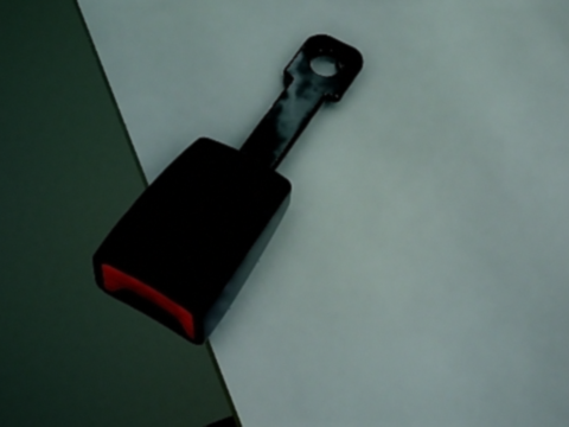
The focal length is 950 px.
How far does the black seat belt buckle @ (160, 254) lie from the point of view of this shot?
(A) 20.3cm (B) 35.2cm (C) 6.7cm (D) 11.7cm

(B)

Which of the point at (427, 30) and the point at (368, 342) is the camera farther from?
(A) the point at (368, 342) (B) the point at (427, 30)

(B)

I'm trying to tell which is farther from the camera, the point at (355, 42) or the point at (159, 268).
(A) the point at (159, 268) (B) the point at (355, 42)

(B)

Looking at this photo, what's the depth of the point at (424, 8)?
(A) 77.2cm (B) 45.2cm

(B)

